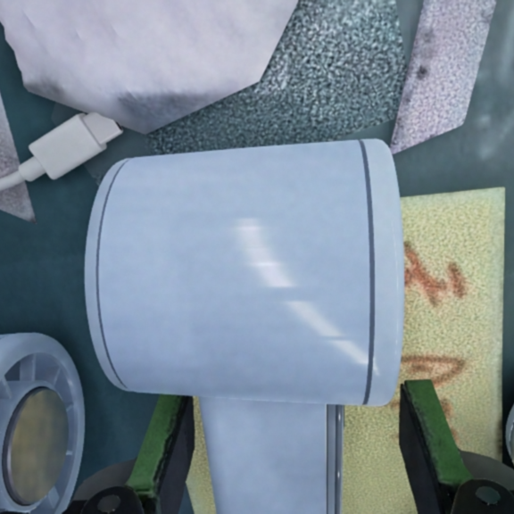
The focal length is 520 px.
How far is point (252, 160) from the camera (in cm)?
10.4
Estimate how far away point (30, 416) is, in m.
0.14
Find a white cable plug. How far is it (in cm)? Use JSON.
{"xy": [83, 140], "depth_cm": 13.4}
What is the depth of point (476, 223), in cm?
14.5
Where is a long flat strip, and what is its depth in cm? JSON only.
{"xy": [435, 49], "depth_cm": 12.8}
